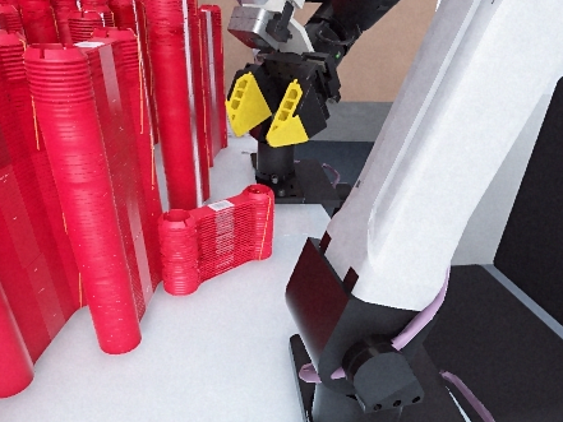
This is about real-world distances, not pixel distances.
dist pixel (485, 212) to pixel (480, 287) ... 898 millimeters
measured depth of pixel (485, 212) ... 1870 millimeters
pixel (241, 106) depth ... 497 millimeters
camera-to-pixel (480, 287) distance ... 1067 millimeters
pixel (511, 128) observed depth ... 220 millimeters
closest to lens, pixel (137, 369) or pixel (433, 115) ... pixel (433, 115)
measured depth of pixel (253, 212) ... 525 millimeters
